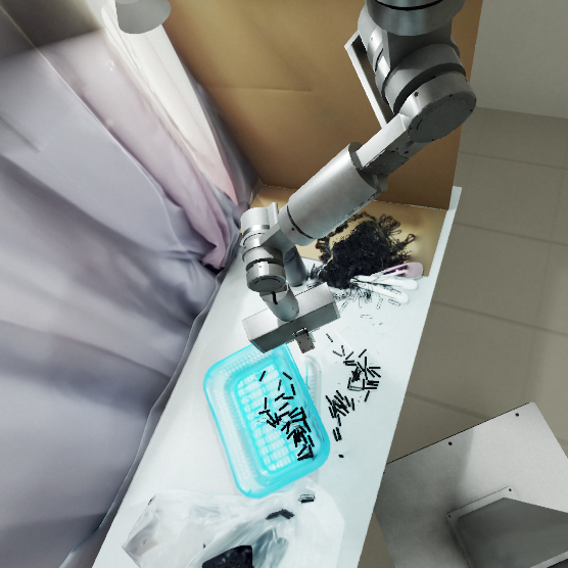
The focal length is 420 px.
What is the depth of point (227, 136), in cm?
100.6
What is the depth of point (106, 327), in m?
0.762
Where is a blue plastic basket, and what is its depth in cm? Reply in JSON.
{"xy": [264, 468], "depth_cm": 86.6}
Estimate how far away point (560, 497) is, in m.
1.058
